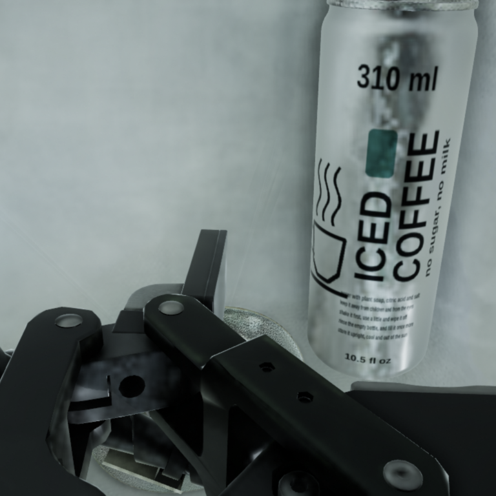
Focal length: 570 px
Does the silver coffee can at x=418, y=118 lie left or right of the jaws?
right
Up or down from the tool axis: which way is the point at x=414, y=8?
up
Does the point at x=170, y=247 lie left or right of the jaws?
left
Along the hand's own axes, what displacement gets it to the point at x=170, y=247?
left: 74 mm / down: 36 mm / forward: 73 mm
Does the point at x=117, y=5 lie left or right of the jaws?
left
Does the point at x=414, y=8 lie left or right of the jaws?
right
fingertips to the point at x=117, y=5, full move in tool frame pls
left: 84 mm / up: 63 mm / forward: 68 mm
